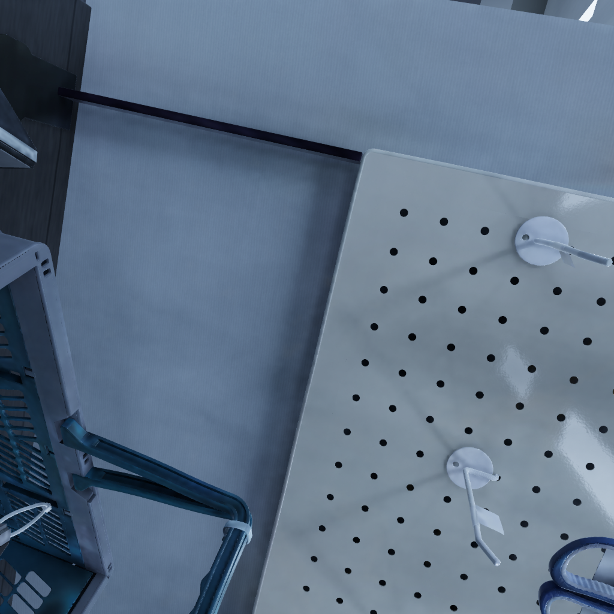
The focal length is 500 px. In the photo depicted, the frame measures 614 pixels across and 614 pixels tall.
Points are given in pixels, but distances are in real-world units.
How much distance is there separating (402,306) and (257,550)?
27.1 cm

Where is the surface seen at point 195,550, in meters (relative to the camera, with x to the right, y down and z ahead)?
(-0.106, 0.232, 0.481)

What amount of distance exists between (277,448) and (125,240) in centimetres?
23.0

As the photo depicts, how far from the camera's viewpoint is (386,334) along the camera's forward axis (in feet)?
1.245

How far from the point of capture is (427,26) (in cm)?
37.3

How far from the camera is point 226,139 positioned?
0.417 metres

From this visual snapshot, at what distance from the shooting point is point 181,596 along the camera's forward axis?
49.2 cm

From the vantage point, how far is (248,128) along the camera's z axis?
380mm

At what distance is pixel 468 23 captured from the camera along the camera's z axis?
0.367 m

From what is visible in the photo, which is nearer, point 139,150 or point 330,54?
point 330,54

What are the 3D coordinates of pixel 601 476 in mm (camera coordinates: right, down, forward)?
(211, 122, 361)

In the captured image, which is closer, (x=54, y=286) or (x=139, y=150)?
(x=54, y=286)

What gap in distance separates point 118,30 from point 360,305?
1.008 ft

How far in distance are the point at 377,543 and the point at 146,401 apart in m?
0.239

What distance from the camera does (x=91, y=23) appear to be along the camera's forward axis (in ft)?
1.398

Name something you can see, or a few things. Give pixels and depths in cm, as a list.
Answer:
- blue crate (59, 436): 29.8 cm

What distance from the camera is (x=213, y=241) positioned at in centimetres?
43.2

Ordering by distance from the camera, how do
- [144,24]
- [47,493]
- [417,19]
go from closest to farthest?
[47,493]
[417,19]
[144,24]
